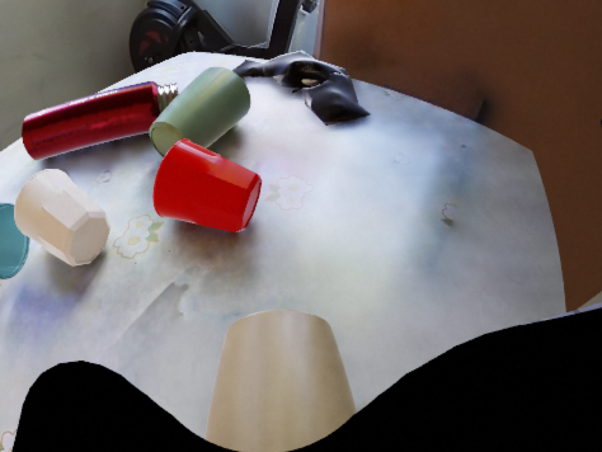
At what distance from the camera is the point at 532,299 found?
21.9 centimetres

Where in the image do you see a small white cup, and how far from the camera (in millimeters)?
[69, 217], 170 millimeters

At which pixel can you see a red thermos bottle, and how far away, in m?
[41, 130], 0.251 m

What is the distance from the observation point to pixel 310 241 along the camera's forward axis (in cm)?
23.9

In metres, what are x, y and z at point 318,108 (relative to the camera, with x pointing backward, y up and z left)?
(-0.374, 0.148, -0.024)

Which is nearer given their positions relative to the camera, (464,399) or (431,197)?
(464,399)

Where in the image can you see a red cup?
[227,189]

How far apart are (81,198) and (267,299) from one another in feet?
0.51

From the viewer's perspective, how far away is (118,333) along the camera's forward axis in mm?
169

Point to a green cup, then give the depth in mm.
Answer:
(217,88), 284 mm

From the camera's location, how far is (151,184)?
0.27 meters

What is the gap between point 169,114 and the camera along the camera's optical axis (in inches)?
10.03

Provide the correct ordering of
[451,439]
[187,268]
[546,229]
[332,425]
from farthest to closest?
[546,229], [187,268], [332,425], [451,439]

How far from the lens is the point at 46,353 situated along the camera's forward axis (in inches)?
5.79

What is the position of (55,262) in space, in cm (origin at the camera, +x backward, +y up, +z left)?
(-19.7, -2.9, 20.1)

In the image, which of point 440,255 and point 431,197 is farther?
point 431,197

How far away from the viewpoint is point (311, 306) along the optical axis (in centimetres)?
20.1

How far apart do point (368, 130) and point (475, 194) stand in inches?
5.94

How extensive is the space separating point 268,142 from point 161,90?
0.14 metres

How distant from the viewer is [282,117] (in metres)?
0.37

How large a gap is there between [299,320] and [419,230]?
0.575ft
